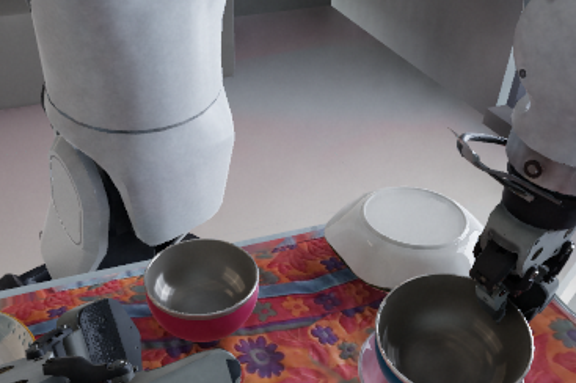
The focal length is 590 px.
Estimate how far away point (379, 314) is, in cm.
49.5
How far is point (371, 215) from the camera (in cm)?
68.9
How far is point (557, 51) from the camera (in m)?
0.311
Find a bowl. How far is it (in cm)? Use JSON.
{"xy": [446, 346], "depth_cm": 53.1}
